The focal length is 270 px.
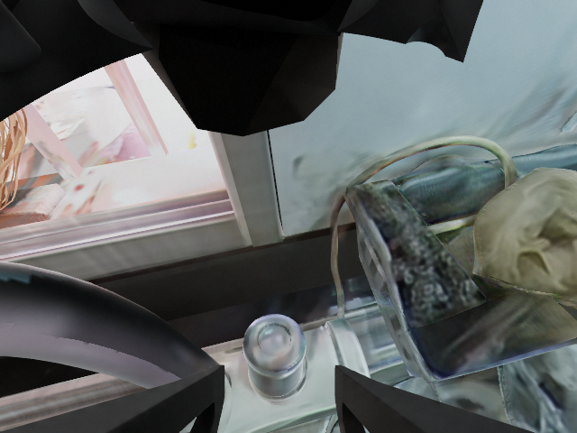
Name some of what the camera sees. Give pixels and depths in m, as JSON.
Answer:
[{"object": "silver tap knob", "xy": [283, 367], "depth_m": 0.137}, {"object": "dark mottled slab", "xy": [418, 258], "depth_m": 0.176}]

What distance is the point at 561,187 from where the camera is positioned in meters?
0.17

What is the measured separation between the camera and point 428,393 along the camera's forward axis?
0.982 feet

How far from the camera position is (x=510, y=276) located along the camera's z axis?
0.17m

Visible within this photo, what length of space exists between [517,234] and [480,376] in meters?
0.31

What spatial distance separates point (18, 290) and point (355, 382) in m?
0.09

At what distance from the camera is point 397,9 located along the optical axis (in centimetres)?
1.6

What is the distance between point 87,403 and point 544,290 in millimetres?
395

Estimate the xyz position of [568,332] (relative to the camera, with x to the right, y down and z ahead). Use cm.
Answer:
(16.6, 6.9, 15.8)

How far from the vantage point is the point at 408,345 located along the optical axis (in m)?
0.17

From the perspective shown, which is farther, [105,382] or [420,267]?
[105,382]

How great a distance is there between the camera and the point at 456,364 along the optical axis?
150 mm

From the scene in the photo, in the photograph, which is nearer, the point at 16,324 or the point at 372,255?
the point at 16,324

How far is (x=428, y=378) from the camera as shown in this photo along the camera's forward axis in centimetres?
15.3

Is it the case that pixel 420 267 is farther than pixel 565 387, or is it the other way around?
pixel 565 387

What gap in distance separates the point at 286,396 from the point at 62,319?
0.466ft

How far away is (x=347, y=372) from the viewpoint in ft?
0.30

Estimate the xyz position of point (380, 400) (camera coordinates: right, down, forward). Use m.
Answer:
(0.021, 0.042, 0.061)
